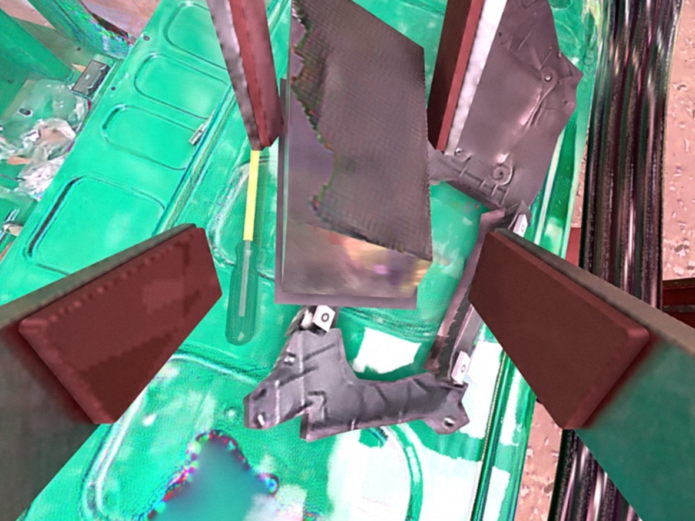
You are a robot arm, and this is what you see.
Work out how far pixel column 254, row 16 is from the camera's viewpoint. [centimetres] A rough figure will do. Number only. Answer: 7
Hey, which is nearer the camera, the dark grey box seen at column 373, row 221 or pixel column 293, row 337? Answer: dark grey box seen at column 373, row 221
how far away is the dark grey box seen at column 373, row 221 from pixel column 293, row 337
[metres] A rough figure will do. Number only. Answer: 0.13
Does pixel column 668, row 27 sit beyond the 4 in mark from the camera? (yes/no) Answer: yes
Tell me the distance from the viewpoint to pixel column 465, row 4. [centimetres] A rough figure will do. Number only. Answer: 7
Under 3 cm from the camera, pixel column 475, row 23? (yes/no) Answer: no
